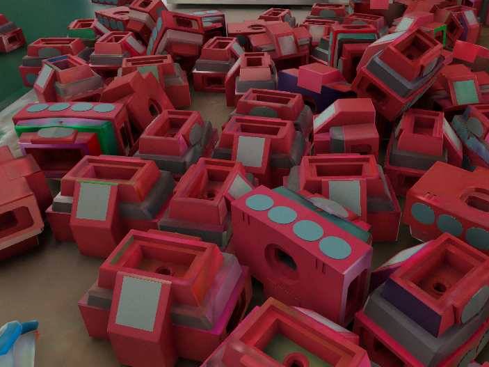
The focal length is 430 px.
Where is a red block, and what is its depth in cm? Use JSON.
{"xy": [398, 81], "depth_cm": 21.3}
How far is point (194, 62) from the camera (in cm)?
31.6
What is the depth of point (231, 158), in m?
0.204
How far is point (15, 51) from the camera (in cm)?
41.0
